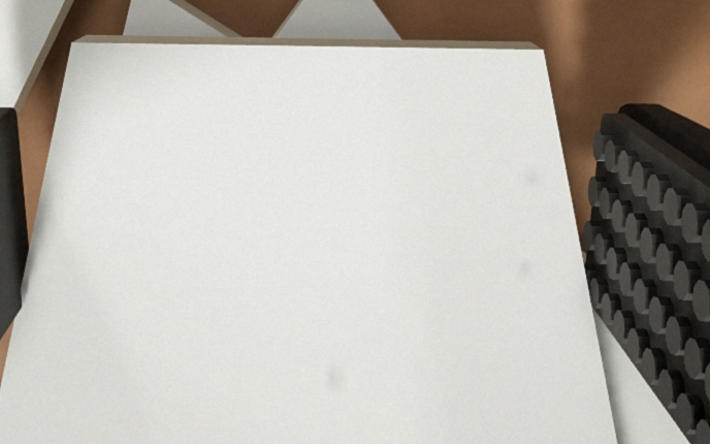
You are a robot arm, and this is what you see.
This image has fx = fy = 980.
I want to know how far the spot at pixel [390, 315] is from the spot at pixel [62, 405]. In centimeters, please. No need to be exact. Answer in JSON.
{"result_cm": 4}

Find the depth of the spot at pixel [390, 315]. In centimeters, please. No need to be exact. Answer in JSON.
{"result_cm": 10}

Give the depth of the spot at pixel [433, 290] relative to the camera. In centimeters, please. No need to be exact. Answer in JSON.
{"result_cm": 10}

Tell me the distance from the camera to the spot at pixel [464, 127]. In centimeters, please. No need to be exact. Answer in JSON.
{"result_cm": 10}

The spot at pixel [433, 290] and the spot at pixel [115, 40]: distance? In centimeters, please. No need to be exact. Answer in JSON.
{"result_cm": 4}

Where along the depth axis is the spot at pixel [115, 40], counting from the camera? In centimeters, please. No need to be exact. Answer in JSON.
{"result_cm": 9}

